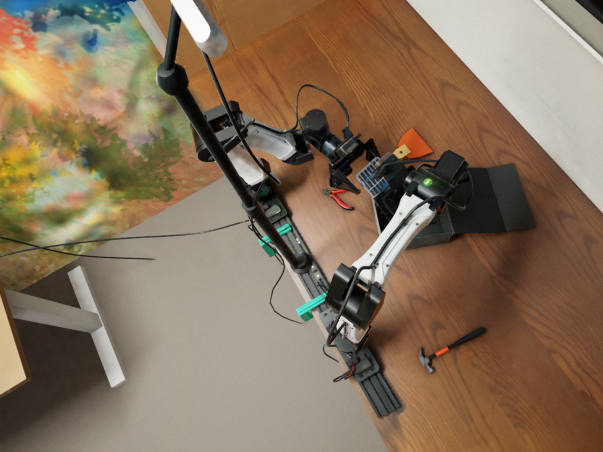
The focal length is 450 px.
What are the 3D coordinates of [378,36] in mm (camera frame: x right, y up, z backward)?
(260, 642, -1523)

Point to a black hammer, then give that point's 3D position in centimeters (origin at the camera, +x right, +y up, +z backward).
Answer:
[474, 333], at (44.2, -27.6, -114.9)

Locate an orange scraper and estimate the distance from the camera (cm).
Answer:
[413,149], 134.8 cm

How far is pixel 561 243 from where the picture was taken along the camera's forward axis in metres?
1.21

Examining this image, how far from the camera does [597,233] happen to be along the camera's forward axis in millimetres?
1203

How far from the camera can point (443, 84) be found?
56.10 inches

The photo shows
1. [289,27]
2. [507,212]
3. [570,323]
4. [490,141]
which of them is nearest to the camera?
[570,323]

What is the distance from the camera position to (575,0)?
1.01 m

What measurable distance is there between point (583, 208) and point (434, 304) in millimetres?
493

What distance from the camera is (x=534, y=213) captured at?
1.25 m

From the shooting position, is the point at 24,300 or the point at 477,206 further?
the point at 24,300

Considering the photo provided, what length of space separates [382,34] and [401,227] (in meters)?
0.99

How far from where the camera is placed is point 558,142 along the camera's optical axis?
1.23m

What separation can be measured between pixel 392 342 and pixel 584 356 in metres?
0.47

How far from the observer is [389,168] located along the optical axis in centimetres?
95.7

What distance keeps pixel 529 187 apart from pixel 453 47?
523 millimetres

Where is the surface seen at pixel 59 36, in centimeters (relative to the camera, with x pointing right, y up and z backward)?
(-69.2, 54.0, -128.2)

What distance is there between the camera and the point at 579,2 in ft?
3.29

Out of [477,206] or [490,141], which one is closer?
[477,206]
